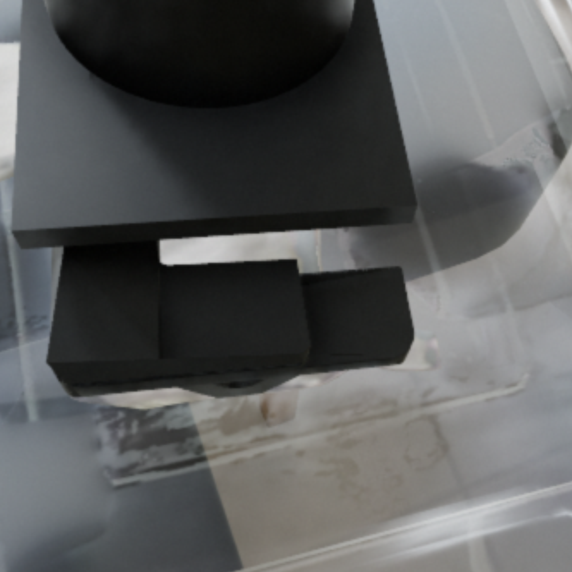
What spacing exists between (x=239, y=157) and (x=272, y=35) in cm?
2.1

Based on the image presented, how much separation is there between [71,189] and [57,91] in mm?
20

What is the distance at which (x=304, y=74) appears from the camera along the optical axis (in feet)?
0.463

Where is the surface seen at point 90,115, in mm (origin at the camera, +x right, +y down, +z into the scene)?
(-33, -29, 137)

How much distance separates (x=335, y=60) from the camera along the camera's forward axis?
14.6cm

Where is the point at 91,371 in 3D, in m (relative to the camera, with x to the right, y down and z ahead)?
(-0.033, 0.015, 0.141)

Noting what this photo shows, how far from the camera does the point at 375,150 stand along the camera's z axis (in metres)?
0.137

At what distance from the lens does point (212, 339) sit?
0.472 feet

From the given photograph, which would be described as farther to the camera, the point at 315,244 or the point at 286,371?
the point at 315,244

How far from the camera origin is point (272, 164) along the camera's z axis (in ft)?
0.441

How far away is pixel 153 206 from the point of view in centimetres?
13.0

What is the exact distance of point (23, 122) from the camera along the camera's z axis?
13.6cm

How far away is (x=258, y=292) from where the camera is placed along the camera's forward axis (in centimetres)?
14.8

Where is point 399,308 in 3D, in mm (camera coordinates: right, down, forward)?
(23, 4, 155)

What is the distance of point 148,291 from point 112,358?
14 mm

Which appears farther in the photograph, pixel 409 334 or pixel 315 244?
pixel 315 244

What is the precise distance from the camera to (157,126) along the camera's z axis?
137 mm

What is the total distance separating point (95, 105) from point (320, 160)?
0.039m

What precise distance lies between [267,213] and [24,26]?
0.188 ft
